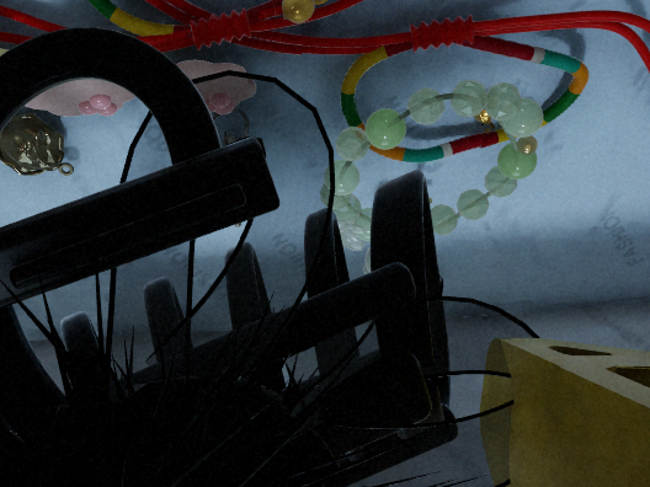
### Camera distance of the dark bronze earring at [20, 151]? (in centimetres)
I'd estimate 16.5 centimetres.

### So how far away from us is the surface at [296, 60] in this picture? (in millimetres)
Looks like 165 millimetres.

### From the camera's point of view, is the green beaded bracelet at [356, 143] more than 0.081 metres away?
yes

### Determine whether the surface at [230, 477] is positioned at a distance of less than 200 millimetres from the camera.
yes

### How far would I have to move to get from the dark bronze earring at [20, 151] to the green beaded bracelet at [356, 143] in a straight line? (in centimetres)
Best guess: 7.2 centimetres.

